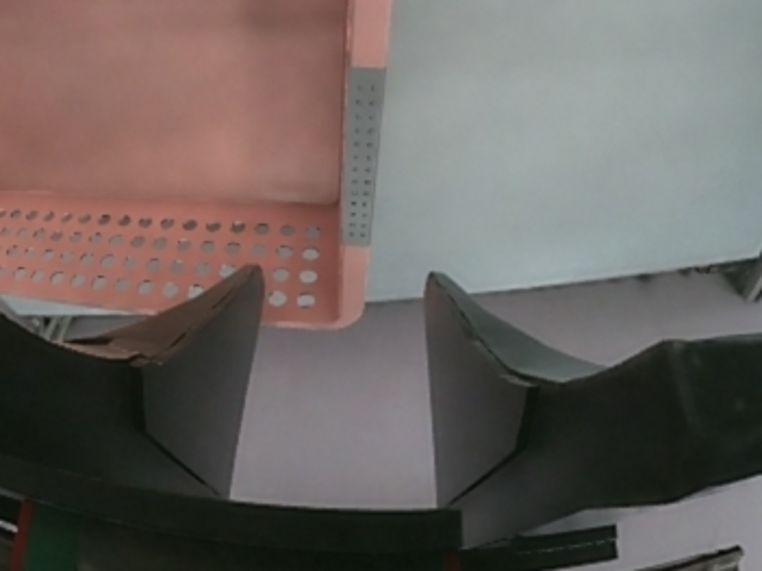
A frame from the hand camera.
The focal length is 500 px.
the pink plastic basket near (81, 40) horizontal side vs hand = Left
the pink plastic basket forward separation from the jaw tips along the approach axis = 0.129 meters
pixel (229, 29) along-axis offset from the fingertips = 0.128 meters
